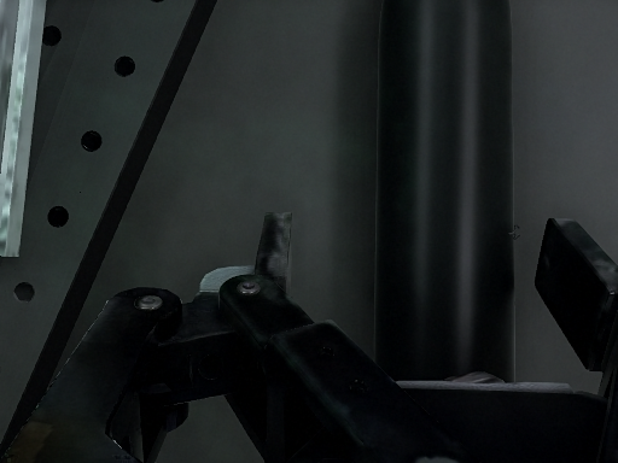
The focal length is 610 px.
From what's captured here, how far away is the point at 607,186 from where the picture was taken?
7.79 inches

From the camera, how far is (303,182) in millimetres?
202

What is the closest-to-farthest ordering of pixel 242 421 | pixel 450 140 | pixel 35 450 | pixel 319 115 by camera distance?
pixel 35 450 < pixel 242 421 < pixel 450 140 < pixel 319 115

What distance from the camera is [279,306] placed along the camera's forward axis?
0.380 ft

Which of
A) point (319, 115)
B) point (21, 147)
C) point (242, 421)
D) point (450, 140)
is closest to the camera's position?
point (242, 421)

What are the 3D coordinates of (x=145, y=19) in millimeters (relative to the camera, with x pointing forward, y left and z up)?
(190, 51, 66)

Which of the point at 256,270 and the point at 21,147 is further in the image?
the point at 21,147

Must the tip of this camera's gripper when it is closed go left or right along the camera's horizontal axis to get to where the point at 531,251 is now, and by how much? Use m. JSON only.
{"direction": "right", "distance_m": 0.043}

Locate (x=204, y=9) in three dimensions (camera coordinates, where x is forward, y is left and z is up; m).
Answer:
(0.198, 0.034, 0.072)

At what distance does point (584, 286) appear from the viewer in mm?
141

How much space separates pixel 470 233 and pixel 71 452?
0.362 feet

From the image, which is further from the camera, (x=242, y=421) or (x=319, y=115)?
(x=319, y=115)

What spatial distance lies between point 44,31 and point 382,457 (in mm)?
173

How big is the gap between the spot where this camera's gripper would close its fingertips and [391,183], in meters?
0.017

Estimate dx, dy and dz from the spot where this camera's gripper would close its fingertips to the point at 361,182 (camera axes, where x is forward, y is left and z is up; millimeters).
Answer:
(27, 11, 18)

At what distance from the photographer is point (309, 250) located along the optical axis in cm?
20.0

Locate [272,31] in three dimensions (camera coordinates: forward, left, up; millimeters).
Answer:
(205, 12, 67)

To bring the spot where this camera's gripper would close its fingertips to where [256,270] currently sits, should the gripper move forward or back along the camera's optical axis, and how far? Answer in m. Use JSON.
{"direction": "back", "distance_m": 0.041}

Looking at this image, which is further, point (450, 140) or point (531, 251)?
point (531, 251)

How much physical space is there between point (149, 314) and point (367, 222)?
0.102m

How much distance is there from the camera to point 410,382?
4.05 inches

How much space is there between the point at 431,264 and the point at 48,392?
0.325ft

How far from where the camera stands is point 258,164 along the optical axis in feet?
0.665

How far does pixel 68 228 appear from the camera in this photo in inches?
7.39

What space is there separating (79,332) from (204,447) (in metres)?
0.056

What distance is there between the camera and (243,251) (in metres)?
0.201

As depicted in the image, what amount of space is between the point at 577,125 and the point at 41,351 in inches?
7.20
